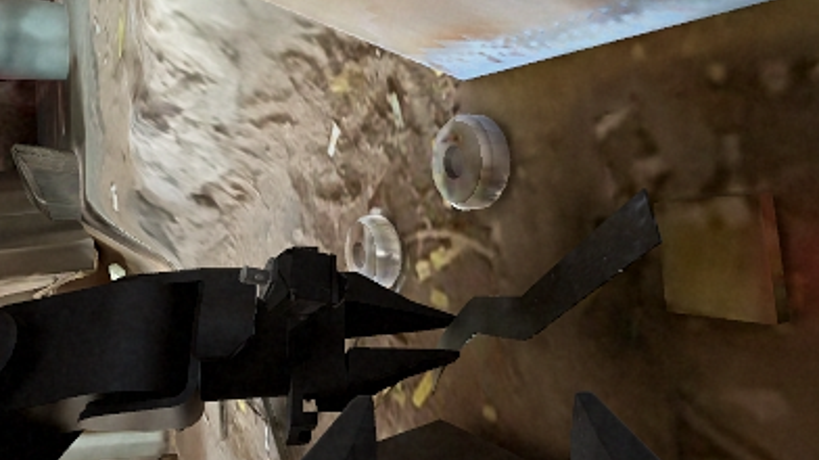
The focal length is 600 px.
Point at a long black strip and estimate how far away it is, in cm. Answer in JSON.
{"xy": [571, 279], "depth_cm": 24.6}
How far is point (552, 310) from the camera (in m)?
0.258
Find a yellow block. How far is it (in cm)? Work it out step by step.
Location: (746, 270)
Opposite edges: (713, 196), (728, 319)
Size in the image = sqrt((728 - 713)^2 + (319 - 196)^2) = 124 px
Physical size: about 6.7 cm
Distance from the camera = focal length * physical size / size in the image = 600 * 6.7 / 124 = 32.4 cm
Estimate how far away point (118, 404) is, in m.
0.290
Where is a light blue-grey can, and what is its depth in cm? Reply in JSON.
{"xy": [13, 28], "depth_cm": 119.5}
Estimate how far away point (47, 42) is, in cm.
123.0
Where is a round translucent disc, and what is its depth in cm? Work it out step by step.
Location: (473, 164)
Opposite edges: (471, 115), (471, 208)
Size in the image = 208 - 115 = 93 px
Physical size: about 7.4 cm
Distance from the camera = focal length * physical size / size in the image = 600 * 7.4 / 93 = 47.7 cm
